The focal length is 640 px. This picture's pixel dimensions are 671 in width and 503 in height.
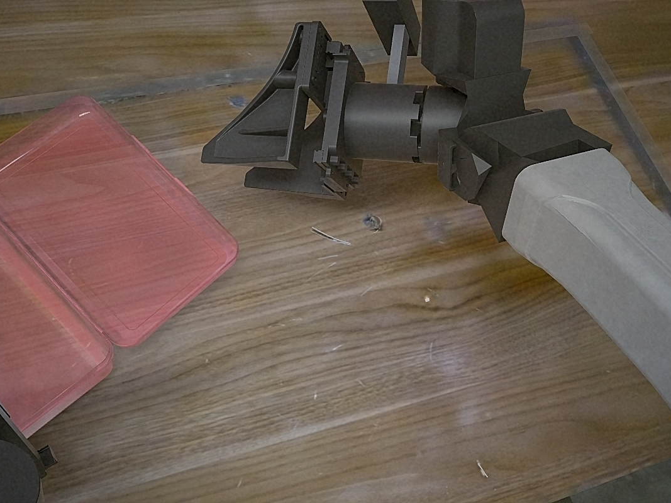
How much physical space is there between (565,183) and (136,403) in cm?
35.9

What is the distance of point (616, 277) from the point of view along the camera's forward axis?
31.5 cm

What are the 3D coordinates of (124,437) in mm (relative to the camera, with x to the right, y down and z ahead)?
(-161, 142, 496)

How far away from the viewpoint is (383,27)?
48.9 centimetres

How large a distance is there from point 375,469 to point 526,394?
15.2cm

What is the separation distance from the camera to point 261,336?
54.8cm

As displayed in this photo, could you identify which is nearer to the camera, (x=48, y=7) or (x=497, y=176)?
(x=497, y=176)

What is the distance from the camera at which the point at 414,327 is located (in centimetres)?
57.3

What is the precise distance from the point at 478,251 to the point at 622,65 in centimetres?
33.9

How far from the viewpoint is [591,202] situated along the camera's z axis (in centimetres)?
33.5

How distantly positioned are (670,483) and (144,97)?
104.8cm

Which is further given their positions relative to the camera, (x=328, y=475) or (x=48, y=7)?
(x=48, y=7)

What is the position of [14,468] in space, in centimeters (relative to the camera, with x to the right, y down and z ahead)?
(-13.4, 9.0, 27.3)

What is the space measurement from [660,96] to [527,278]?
322mm

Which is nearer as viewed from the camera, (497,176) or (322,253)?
(497,176)

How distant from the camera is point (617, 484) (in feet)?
4.042

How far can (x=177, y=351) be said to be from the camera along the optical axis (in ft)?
1.742

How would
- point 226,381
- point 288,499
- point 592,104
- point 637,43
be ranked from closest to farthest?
point 288,499 → point 226,381 → point 592,104 → point 637,43

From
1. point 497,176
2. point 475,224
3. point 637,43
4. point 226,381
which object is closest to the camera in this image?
point 497,176

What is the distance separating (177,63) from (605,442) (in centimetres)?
54.3

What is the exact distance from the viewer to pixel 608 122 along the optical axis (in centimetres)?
72.1

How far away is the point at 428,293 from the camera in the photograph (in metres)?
0.590

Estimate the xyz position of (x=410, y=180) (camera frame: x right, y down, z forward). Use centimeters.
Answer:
(7.6, -7.1, 64.3)
